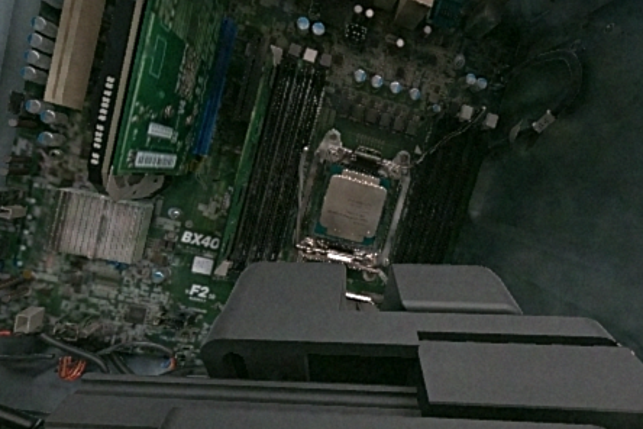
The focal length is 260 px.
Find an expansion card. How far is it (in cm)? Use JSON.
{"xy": [144, 123], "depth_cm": 12.0}
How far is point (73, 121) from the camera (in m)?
0.171
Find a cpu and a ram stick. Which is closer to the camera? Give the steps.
Cpu: pixel (346, 200), depth ~ 18.9 cm
Ram stick: pixel (271, 70), depth ~ 16.1 cm
Comparison: 16.1 < 18.9
Answer: ram stick
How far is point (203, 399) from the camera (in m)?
0.037
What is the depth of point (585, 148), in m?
0.135
